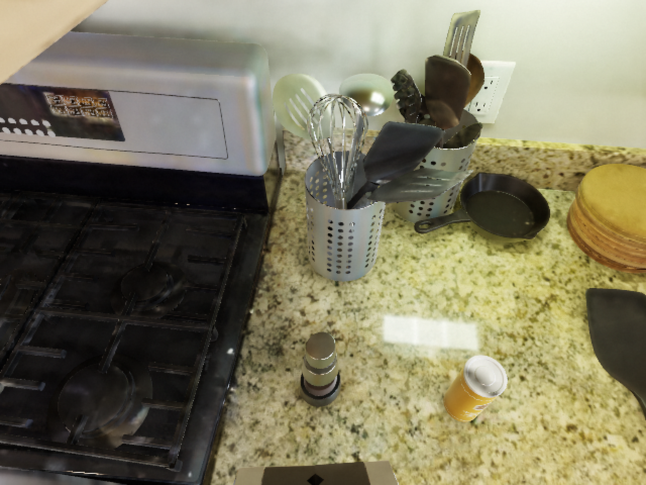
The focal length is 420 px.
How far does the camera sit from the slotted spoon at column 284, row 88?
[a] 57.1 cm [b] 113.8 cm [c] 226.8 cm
a
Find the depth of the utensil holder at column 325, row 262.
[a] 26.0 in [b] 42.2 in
a
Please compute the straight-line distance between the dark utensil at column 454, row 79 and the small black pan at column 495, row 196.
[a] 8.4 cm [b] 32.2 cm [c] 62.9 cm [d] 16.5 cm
b
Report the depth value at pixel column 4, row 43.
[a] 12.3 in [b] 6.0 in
b
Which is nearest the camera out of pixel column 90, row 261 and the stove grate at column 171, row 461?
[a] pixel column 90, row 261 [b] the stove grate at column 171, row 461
b
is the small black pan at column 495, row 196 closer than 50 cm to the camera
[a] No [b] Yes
a
